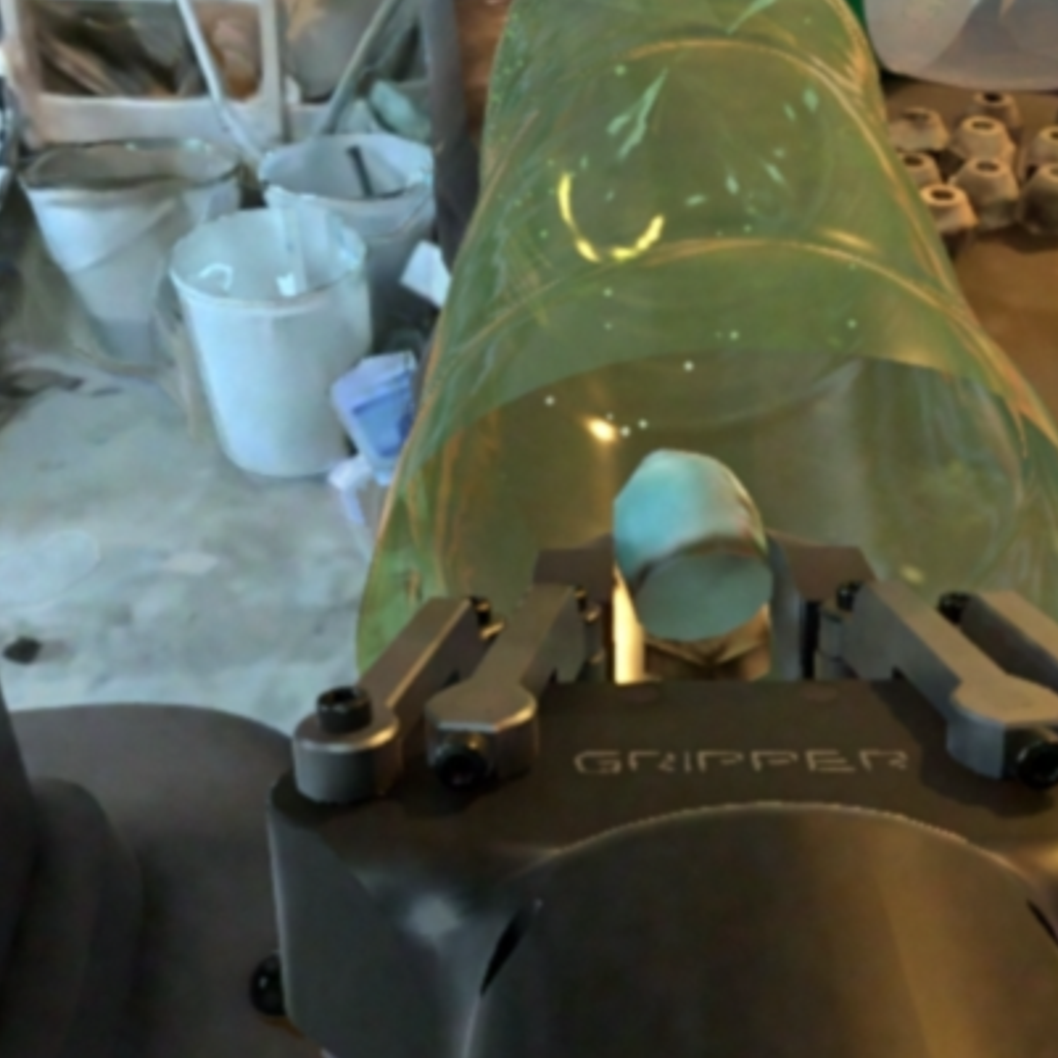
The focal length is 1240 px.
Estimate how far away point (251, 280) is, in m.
1.588
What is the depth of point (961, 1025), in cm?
6.9
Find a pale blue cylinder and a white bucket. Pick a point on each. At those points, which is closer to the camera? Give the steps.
Pale blue cylinder: at (676, 579), depth ≈ 20.7 cm
White bucket: at (360, 193), depth ≈ 174.8 cm
Depths: 20.7 < 174.8
Closer: pale blue cylinder
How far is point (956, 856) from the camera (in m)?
0.090
